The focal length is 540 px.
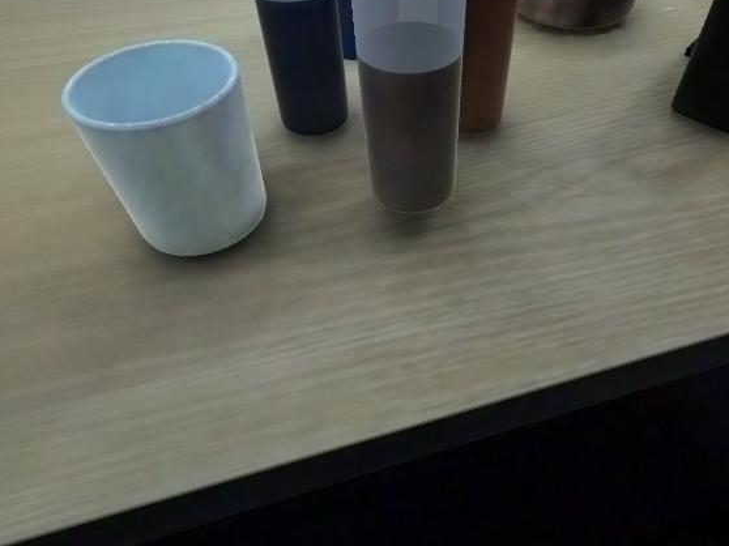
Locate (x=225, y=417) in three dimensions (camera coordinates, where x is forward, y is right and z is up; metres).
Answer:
(0.243, -0.059, -0.061)

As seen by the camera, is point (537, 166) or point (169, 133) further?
point (537, 166)

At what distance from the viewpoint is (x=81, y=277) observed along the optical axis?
0.990 feet

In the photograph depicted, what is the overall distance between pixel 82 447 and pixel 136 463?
0.083ft

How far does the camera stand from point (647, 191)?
31.2 cm

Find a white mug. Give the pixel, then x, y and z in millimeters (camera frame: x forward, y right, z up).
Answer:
(182,179), at (258, -84, 44)

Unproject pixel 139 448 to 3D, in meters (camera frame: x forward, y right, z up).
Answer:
(0.238, -0.092, -0.072)

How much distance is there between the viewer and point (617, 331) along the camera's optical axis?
0.252 meters

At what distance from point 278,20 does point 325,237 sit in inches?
5.02

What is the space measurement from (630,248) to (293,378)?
191 millimetres

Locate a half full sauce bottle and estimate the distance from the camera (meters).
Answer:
(413, 158), 0.255 meters

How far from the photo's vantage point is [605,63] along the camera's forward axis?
40.9 cm

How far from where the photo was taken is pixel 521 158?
0.340m

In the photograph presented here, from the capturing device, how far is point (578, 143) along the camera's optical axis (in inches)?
13.62

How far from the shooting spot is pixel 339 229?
0.311m

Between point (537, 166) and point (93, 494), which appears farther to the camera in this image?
point (537, 166)

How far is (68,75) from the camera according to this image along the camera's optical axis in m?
0.444

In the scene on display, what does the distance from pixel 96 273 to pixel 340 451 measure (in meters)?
0.167

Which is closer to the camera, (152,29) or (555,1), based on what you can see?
(555,1)
